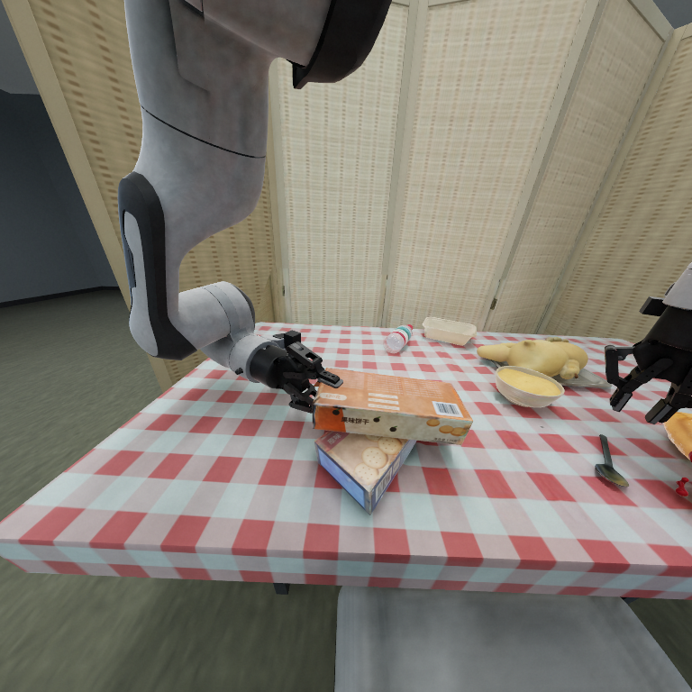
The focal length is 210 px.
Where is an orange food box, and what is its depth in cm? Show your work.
Pixel: (392, 417)
Endpoints: (314, 397), (470, 414)
Apparent size = sqrt((470 - 314)^2 + (414 - 397)^2) = 157 px
Real size: about 22.2 cm
Distance from the camera = focal length * real size / apparent size = 210 * 22.2 / 157 = 29.7 cm
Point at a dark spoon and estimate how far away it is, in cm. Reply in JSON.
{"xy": [614, 477], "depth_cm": 31.6}
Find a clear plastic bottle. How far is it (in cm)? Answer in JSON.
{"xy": [390, 344], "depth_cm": 65.5}
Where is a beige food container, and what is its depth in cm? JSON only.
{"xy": [449, 334], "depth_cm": 73.1}
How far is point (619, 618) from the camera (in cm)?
40.7
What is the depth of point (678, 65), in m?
0.709
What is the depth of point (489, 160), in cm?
73.4
